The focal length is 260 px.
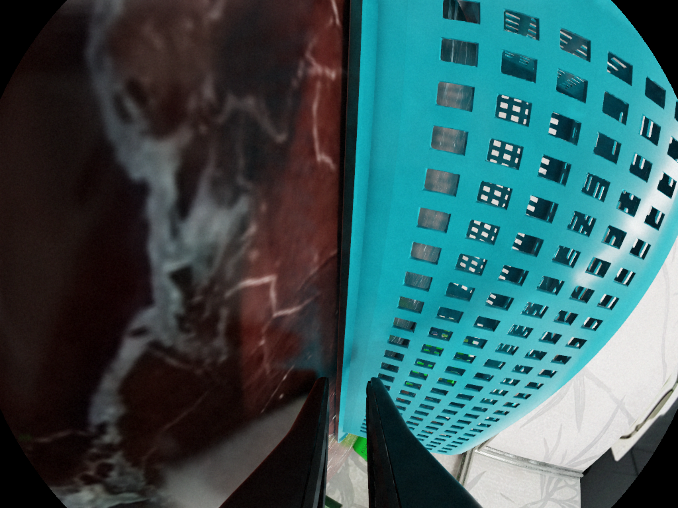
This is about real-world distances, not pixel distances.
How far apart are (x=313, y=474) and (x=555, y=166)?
0.935 feet

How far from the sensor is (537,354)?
12.0 centimetres

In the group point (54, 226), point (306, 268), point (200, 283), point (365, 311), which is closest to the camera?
point (54, 226)

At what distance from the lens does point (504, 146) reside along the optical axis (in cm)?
20.8

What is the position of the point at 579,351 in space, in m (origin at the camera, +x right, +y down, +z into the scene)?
(0.092, 0.037, 0.062)

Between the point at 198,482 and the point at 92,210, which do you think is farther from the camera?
the point at 198,482

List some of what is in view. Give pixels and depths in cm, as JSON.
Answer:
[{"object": "teal plastic basket", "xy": [394, 168], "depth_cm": 5.9}]

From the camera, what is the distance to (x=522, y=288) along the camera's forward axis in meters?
0.062

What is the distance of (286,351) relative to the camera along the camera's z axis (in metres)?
0.065

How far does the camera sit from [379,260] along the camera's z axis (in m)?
0.076

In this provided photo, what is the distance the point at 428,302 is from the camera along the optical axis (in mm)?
78

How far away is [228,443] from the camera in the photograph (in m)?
0.054

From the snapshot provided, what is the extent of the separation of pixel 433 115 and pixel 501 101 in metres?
0.232

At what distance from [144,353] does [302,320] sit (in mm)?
43

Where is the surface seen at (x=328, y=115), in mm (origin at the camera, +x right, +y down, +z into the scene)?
(-2, -28, 46)

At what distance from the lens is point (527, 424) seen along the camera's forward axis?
1.751 ft

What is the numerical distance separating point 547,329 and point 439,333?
0.824ft

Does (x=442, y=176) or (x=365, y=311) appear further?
(x=442, y=176)
